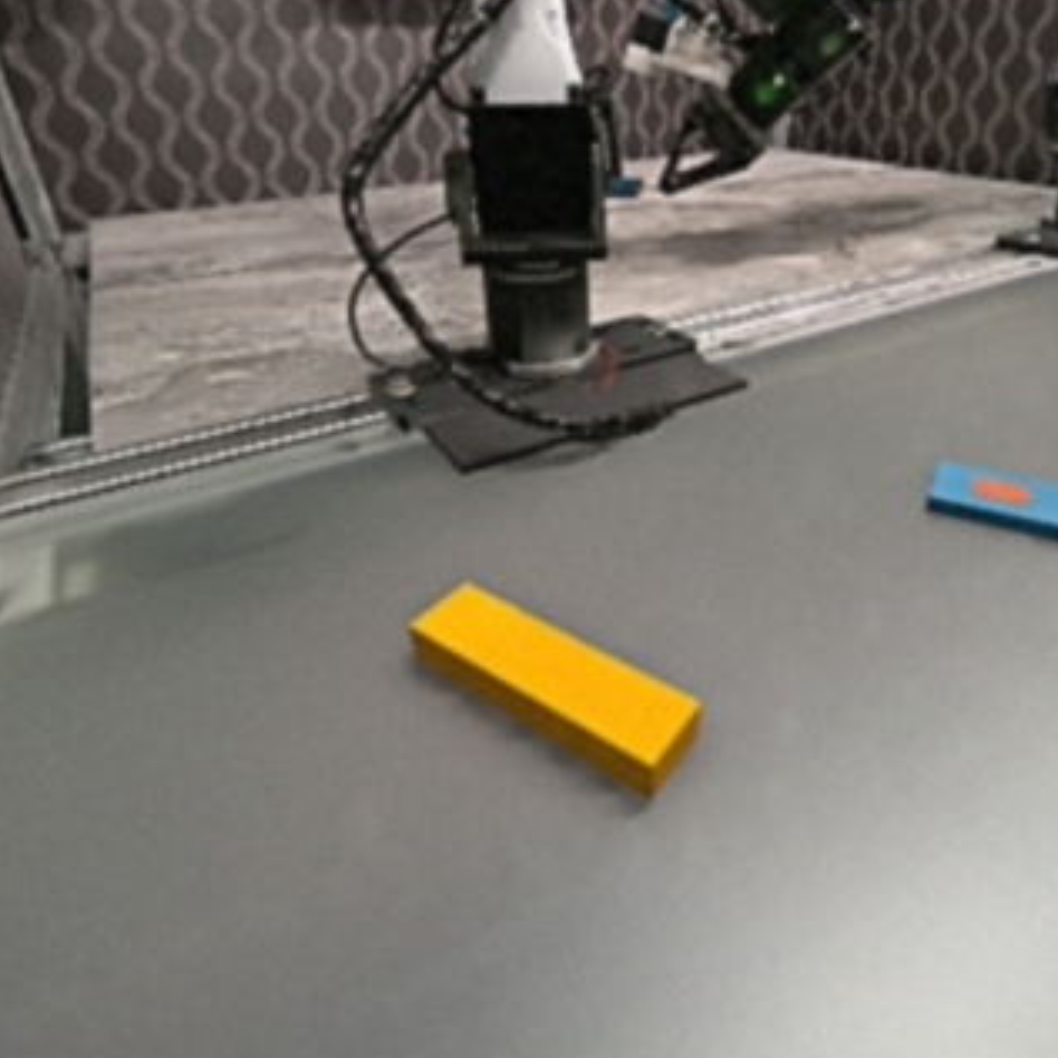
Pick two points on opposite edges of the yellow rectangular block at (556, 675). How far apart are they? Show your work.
Real span ~ 3.0 cm
Edges: (526, 726), (578, 639)
Span in pixels = sqrt((578 - 526)**2 + (726 - 639)**2) = 101 px
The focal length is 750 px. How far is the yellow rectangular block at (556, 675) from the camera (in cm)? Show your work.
Depth = focal length * real span / span in pixels = 750 * 3.0 / 101 = 22.3 cm
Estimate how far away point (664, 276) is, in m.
0.67
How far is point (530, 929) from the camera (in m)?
0.18
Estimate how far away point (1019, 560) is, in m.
0.29
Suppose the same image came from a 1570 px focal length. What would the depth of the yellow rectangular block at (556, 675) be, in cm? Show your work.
Depth = focal length * real span / span in pixels = 1570 * 3.0 / 101 = 46.6 cm
